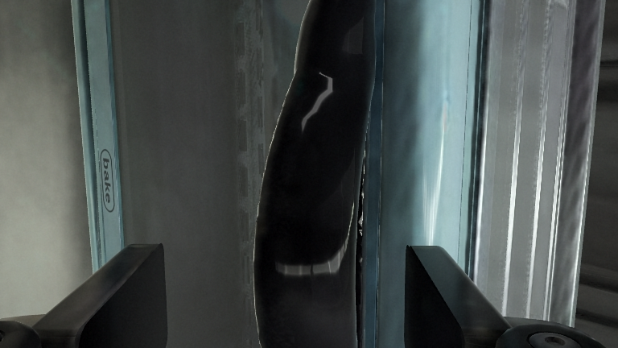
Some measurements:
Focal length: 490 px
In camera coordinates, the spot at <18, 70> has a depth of 23.0 cm.
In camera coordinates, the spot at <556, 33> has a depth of 21.1 cm.
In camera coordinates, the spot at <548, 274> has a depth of 25.0 cm.
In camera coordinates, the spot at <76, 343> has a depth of 6.1 cm.
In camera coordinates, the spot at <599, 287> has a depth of 151.4 cm.
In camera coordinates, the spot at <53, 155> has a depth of 24.6 cm.
